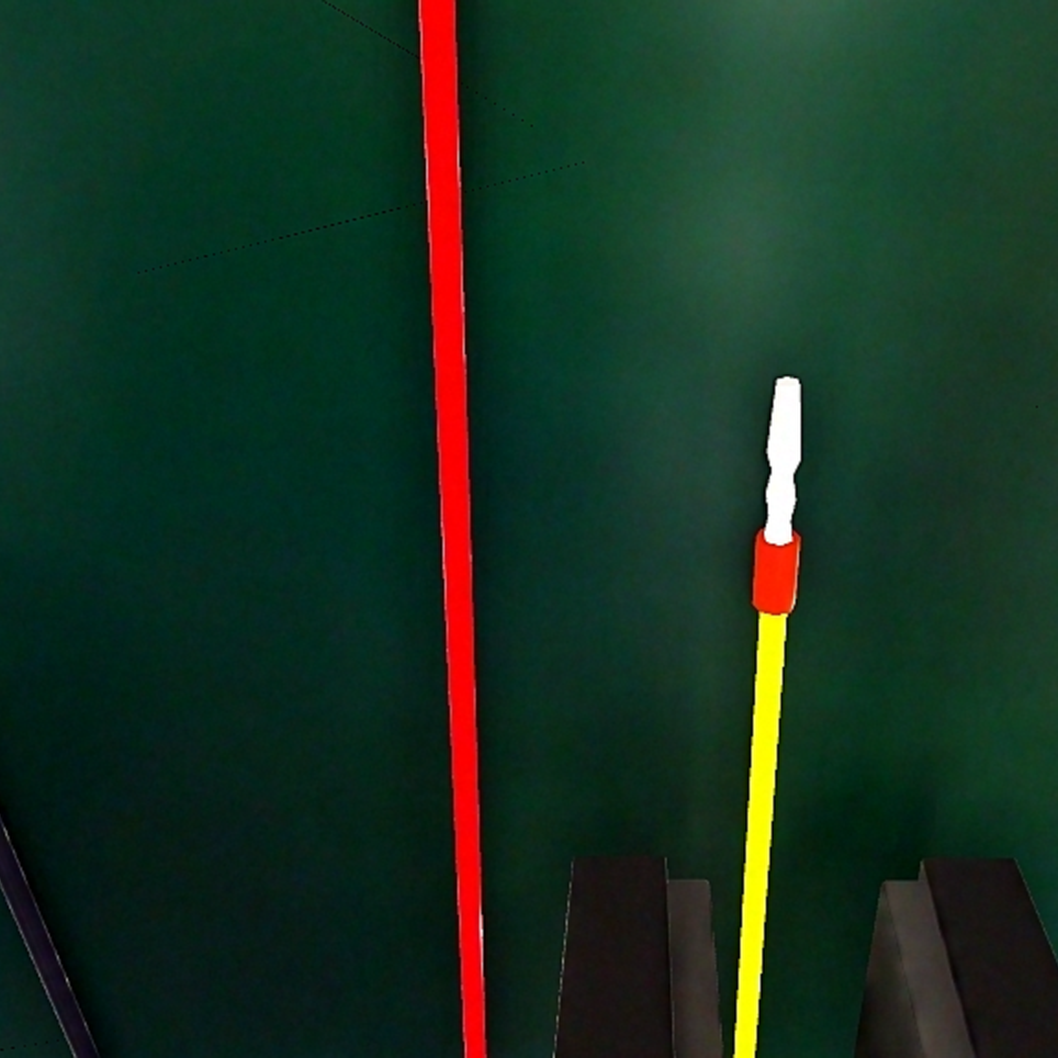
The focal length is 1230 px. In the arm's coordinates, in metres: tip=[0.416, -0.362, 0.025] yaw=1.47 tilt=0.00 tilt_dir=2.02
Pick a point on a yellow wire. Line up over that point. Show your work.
Yellow wire: at (772, 608)
Spot straight below the gripper: (766, 877)
Error right in the picture ~ -0.001 m
Error up in the picture ~ 0.029 m
Picture right, in the arm's axes = (cos(yaw), sin(yaw)) = (cos(1.47), sin(1.47)) = (0.101, 0.995)
Picture up, in the arm's axes = (-sin(yaw), cos(yaw)) = (-0.995, 0.101)
Move = error right * picture right + error up * picture up = -0.001 * (0.101, 0.995) + 0.029 * (-0.995, 0.101) = (-0.029, 0.002) m
Goal = tip + move = (0.416, -0.362) + (-0.029, 0.002) = (0.387, -0.360) m
Length of the move = sqrt((-0.029)**2 + 0.002**2) = 0.029 m
Lined up already (within 0.02 m)? 0.029 >= 0.02, so no
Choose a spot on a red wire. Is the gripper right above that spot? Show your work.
Red wire: at (460, 647)
Spot straight below the gripper: (766, 877)
Error right in the picture ~ -0.024 m
Error up in the picture ~ 0.025 m
Picture right, in the arm's axes = (cos(yaw), sin(yaw)) = (cos(1.47), sin(1.47)) = (0.101, 0.995)
Picture up, in the arm's axes = (-sin(yaw), cos(yaw)) = (-0.995, 0.101)
Move = error right * picture right + error up * picture up = -0.024 * (0.101, 0.995) + 0.025 * (-0.995, 0.101) = (-0.027, -0.021) m
Goal = tip + move = (0.416, -0.362) + (-0.027, -0.021) = (0.389, -0.383) m
Length of the move = sqrt((-0.027)**2 + (-0.021)**2) = 0.034 m
Lined up (within 0.02 m)? 0.034 >= 0.02, so no
